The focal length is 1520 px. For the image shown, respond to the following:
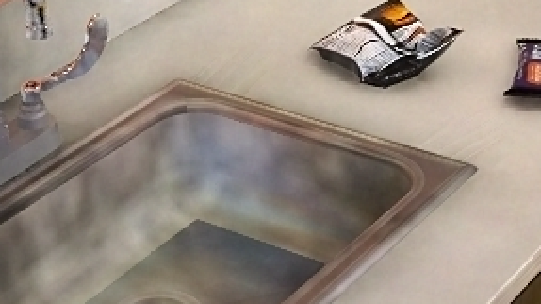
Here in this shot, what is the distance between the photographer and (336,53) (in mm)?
1641

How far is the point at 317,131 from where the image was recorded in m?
1.525

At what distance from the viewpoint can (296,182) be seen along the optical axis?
5.102 ft

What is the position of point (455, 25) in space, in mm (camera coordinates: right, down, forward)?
(212, -145, 1742)

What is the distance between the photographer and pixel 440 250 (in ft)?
4.380

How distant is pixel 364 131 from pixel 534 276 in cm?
27.1

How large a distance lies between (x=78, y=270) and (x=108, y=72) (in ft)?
0.857

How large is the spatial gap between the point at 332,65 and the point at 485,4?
0.786 feet

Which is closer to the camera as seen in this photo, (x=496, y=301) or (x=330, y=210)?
(x=496, y=301)

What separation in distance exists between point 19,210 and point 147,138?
0.191m

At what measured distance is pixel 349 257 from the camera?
132.3 centimetres

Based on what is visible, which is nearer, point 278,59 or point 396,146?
point 396,146

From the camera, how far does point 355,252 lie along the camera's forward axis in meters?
1.330

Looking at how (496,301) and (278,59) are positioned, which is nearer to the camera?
(496,301)

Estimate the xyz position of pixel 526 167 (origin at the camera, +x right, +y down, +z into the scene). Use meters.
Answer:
(0.247, 0.015, 1.457)

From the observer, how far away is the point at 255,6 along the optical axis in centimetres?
180.4

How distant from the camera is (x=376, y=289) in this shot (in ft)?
4.214
